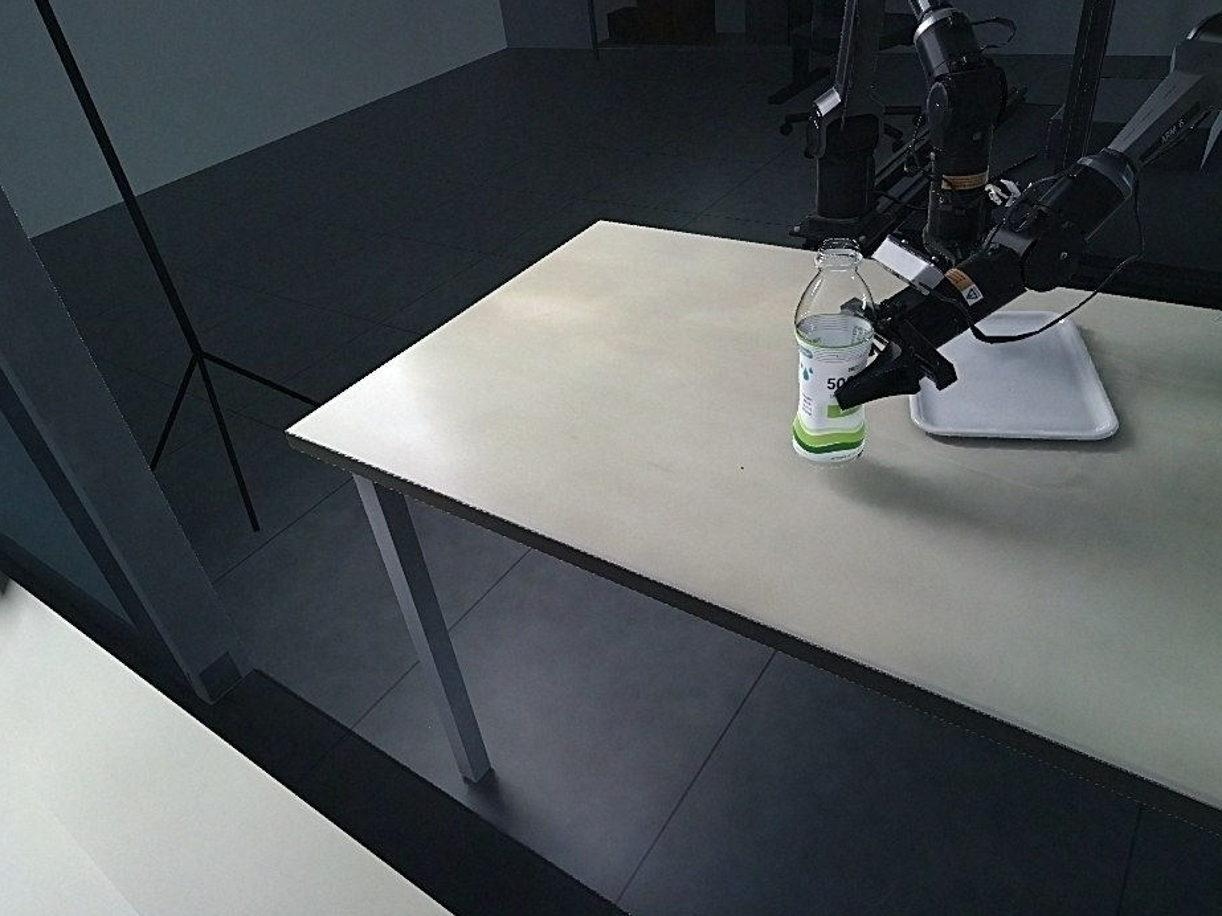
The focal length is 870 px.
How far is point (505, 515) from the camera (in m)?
0.896
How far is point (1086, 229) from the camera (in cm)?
79.7
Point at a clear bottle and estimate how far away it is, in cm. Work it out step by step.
Pixel: (824, 309)
Edge pixels: (833, 468), (836, 238)
Size in pixels = √((836 - 833)² + (468 - 238)²) = 230 px
True size ≈ 22.2 cm
Distance = focal length × true size / size in pixels = 870 × 22.2 / 230 = 84.0 cm
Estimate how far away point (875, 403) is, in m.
0.972
